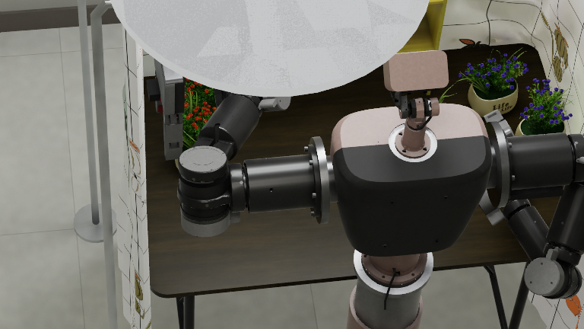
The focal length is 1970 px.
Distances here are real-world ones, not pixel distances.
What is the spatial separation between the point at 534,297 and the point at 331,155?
1.445 m

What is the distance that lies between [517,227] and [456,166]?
0.360m

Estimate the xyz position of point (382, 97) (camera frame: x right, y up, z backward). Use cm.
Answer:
(21.4, 15.7, -465.0)

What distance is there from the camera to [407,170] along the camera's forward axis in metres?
3.681

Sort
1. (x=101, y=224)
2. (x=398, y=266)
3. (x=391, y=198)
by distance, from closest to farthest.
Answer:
(x=391, y=198) < (x=398, y=266) < (x=101, y=224)

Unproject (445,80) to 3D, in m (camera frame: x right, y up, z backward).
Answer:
(0.281, 0.153, -3.599)

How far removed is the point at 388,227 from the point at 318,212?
140 mm

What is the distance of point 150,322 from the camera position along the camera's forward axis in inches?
162.36

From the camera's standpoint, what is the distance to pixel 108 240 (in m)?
3.800

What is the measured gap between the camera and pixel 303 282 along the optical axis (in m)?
4.358

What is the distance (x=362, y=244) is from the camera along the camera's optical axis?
12.592 ft

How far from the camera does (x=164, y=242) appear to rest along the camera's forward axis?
4393 mm

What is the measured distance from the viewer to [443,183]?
3.680 metres

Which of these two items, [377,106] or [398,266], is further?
[377,106]

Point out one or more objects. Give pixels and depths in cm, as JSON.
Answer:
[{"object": "purple flowered plant", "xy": [487, 96], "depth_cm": 458.9}]

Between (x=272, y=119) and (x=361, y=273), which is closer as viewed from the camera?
(x=361, y=273)

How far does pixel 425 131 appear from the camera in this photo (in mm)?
3680

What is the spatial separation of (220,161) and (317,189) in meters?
0.190
